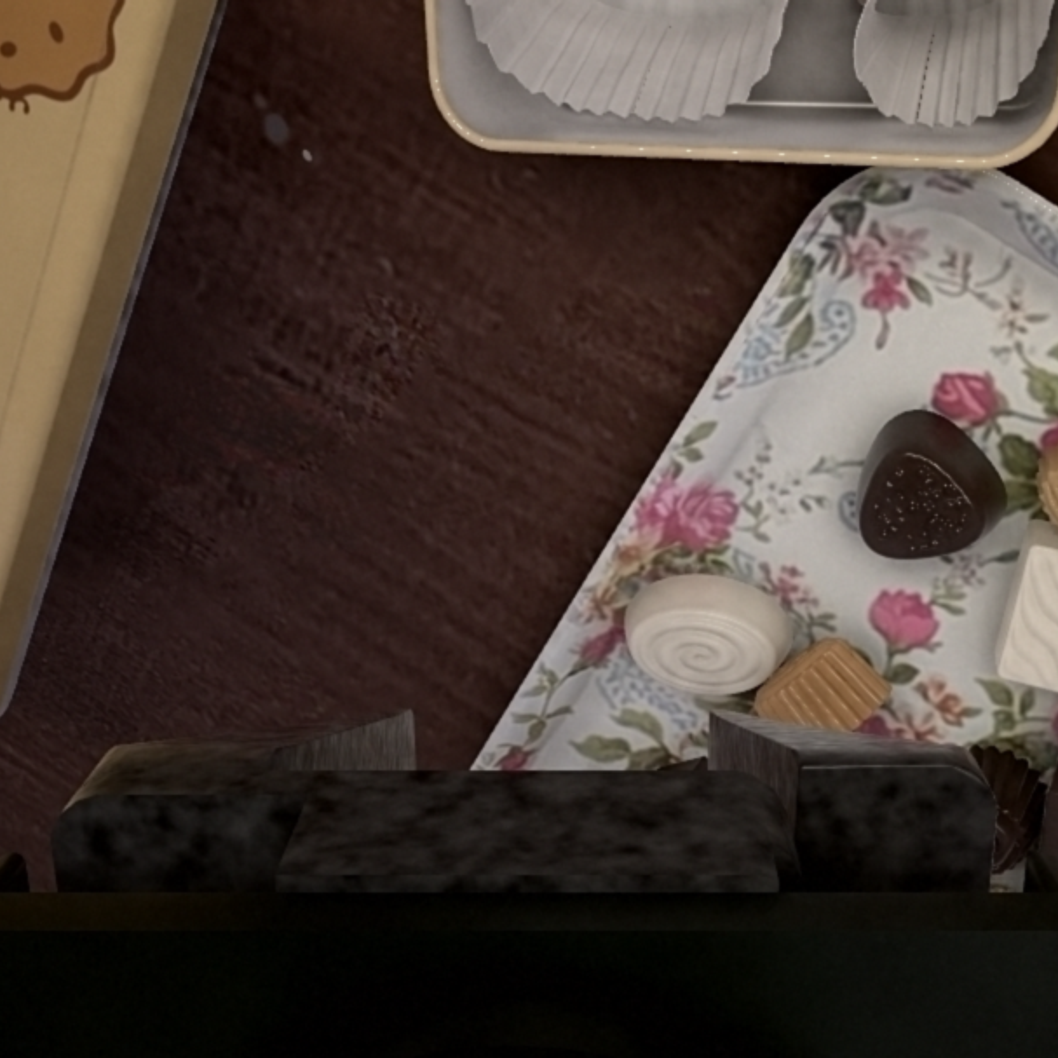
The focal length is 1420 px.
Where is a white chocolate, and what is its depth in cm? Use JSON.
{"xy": [720, 624], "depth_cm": 32.4}
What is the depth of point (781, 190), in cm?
30.1
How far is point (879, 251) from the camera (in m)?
0.294
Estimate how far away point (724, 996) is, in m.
0.118
